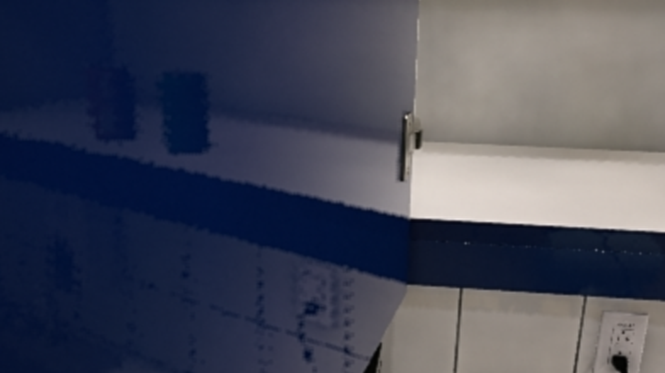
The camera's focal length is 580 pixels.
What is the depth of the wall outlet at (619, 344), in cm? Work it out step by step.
Physical size ≈ 7.5 cm
Edge pixels: (597, 341), (642, 348)
Size in pixels = √((642 − 597)² + (348 − 341)²) = 46 px
Depth = focal length × physical size ÷ size in pixels = 580 × 7.5 ÷ 46 = 94.6 cm
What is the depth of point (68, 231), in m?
0.152
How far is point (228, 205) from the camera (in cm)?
22.9
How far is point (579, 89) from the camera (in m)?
0.829
